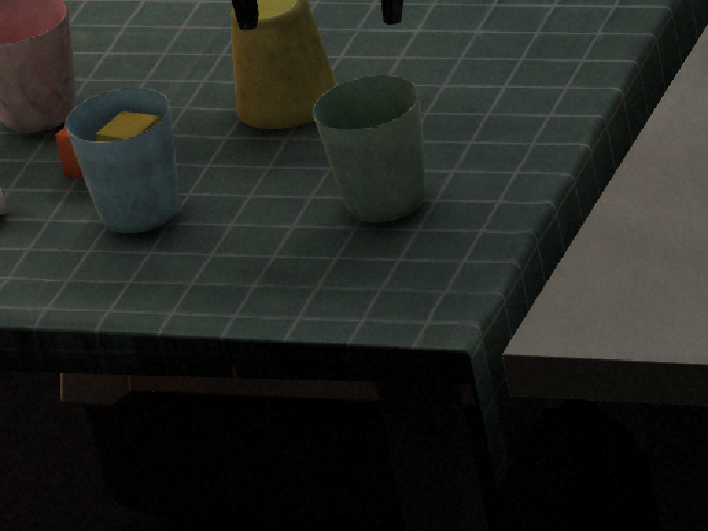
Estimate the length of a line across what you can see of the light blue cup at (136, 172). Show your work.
True size ~ 10.4 cm
Opposite edges: (109, 90), (155, 227)
Size in pixels = sqrt((155 - 109)**2 + (227 - 90)**2) = 145 px
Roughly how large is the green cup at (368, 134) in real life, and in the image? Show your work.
True size ~ 10.4 cm
Opposite edges: (364, 76), (375, 222)
Size in pixels = sqrt((375 - 364)**2 + (222 - 76)**2) = 146 px
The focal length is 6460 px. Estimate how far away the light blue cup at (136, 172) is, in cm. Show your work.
Depth = focal length * true size / size in pixels = 6460 * 10.4 / 145 = 463.3 cm
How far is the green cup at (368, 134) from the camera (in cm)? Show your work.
Depth = focal length * true size / size in pixels = 6460 * 10.4 / 146 = 460.2 cm
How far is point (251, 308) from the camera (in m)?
4.438
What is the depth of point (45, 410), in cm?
584.2
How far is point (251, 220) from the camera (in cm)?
454.5
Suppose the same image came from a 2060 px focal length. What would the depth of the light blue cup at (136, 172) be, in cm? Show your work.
Depth = focal length * true size / size in pixels = 2060 * 10.4 / 145 = 147.8 cm
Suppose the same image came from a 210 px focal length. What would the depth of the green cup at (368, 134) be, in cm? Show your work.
Depth = focal length * true size / size in pixels = 210 * 10.4 / 146 = 15.0 cm
